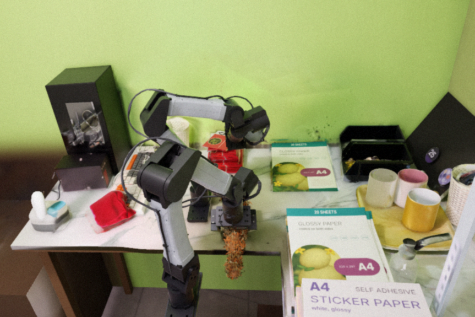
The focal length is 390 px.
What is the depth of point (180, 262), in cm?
92.5
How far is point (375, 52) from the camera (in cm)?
139.1
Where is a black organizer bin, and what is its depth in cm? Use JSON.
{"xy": [372, 149], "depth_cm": 141.7}
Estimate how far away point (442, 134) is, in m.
1.354
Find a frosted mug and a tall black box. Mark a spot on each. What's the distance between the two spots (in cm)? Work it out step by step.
Frosted mug: pixel (380, 198), depth ≈ 123.4 cm
Tall black box: pixel (92, 113), depth ≈ 143.3 cm
Difference across the image ≈ 100.0 cm
Depth difference = 143.3 − 123.4 = 19.9 cm
Distance = √(difference across the image² + depth difference²) = √(100.0² + 19.9²) = 102.0 cm
